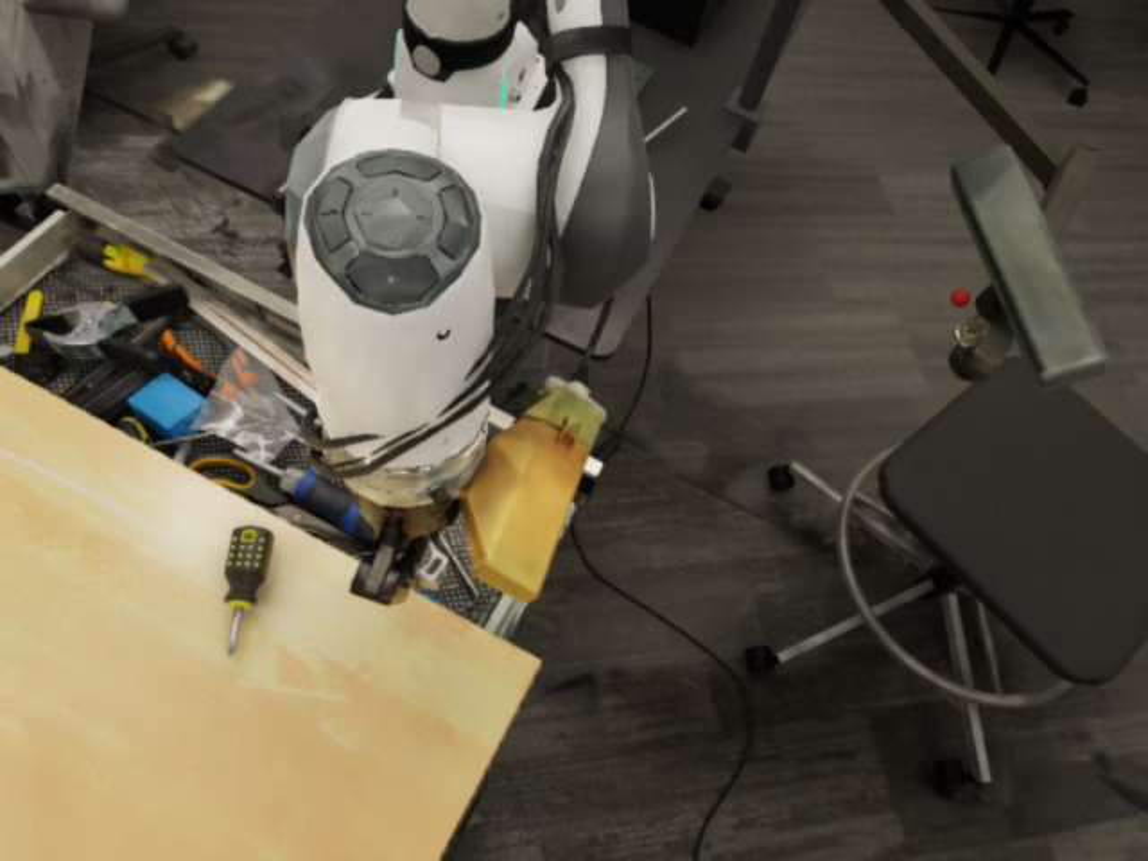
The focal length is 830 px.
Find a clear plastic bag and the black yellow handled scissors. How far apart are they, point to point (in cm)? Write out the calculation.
Clear plastic bag: at (252, 391), depth ≈ 83.0 cm
Black yellow handled scissors: at (262, 490), depth ≈ 79.4 cm
Offset in the image plane ≈ 9.9 cm
Depth offset = 83.0 − 79.4 = 3.6 cm
Total distance = √(offset in the image plane² + depth offset²) = √(9.9² + 3.6²) = 10.5 cm
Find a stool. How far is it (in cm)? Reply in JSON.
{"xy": [1025, 499], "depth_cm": 126.5}
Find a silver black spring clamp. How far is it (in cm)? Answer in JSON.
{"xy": [42, 330], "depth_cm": 81.5}
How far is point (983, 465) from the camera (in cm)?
128.4
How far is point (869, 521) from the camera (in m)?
1.617
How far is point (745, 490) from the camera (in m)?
1.768
